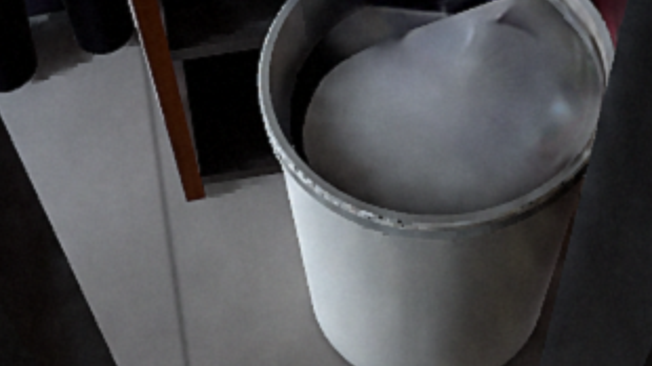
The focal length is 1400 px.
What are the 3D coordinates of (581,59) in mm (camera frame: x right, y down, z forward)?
(213, -103, 1210)

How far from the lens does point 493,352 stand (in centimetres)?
143.0

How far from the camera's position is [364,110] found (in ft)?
3.896

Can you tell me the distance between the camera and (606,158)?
0.921m

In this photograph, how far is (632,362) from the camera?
3.124ft

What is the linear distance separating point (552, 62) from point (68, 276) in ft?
1.561

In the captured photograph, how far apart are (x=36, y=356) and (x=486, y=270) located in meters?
0.549

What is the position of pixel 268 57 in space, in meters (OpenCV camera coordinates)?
(-0.049, -0.106, 1.197)

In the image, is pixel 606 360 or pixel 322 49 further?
pixel 322 49

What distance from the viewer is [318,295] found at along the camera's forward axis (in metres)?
1.416

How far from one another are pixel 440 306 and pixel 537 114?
208 millimetres

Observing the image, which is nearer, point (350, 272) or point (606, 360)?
point (606, 360)

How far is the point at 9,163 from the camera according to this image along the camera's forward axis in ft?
2.594

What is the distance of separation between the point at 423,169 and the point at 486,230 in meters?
0.072

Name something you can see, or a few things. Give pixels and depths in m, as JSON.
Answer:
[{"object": "white container", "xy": [396, 291], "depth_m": 1.260}]

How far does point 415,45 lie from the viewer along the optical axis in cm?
122.0

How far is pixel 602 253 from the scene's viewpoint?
97.8 centimetres
